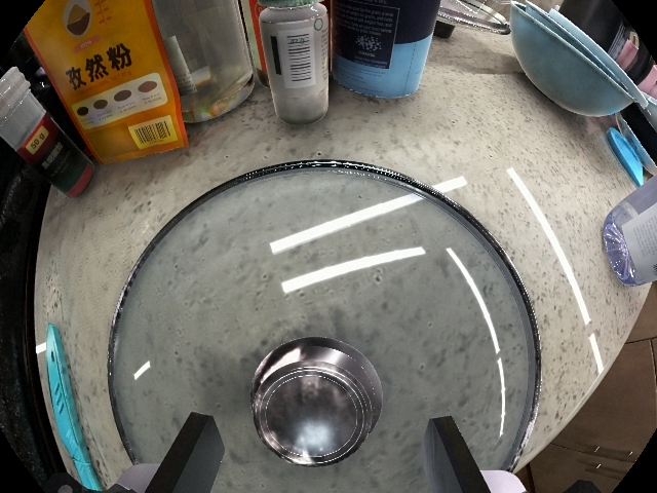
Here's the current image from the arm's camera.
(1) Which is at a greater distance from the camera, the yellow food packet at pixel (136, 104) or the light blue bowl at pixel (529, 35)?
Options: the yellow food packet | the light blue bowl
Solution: the light blue bowl
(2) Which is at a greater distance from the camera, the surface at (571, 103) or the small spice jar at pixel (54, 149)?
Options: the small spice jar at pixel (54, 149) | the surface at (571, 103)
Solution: the surface at (571, 103)
